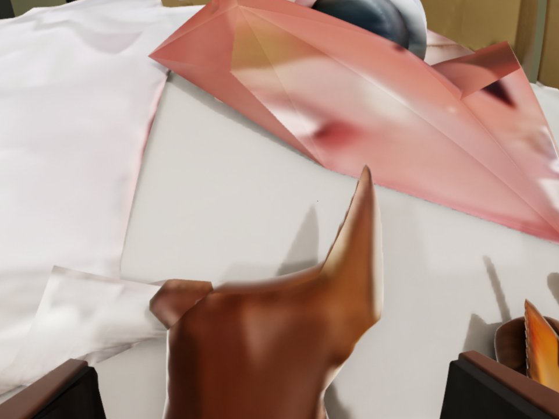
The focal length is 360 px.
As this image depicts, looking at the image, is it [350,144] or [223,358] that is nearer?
[223,358]

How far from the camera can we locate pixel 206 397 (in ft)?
0.26

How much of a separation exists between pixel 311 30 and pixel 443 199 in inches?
4.44

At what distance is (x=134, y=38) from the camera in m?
0.29

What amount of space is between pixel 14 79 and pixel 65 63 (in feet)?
0.16

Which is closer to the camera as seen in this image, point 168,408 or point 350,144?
point 168,408

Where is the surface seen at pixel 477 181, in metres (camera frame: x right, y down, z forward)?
(0.105, -0.013, 0.170)

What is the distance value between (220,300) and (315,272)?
0.03 meters

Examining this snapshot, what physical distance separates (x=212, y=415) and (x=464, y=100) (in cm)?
17.6

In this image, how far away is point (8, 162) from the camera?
0.17 m

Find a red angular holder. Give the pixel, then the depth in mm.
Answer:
(274,61), 172 mm

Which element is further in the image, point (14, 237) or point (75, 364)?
point (14, 237)

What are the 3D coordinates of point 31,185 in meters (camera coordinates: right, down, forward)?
(-0.135, -0.011, 0.163)

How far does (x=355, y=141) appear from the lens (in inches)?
7.18

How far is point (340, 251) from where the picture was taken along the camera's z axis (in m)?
0.11

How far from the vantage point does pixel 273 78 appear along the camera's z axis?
7.02 inches

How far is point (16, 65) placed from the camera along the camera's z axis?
242mm

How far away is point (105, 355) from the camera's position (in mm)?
122
